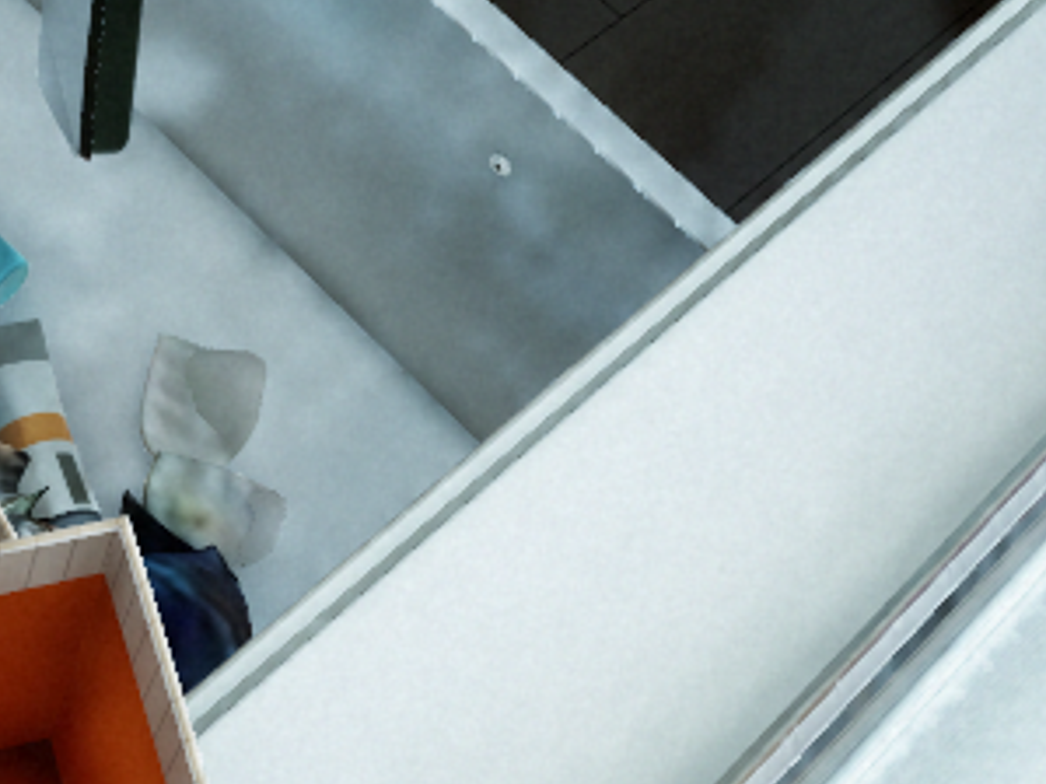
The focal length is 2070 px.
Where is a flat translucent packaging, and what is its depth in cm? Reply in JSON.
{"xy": [211, 397], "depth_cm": 85.8}
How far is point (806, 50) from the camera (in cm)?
188.6
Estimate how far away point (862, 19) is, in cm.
192.0
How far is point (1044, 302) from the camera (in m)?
0.461
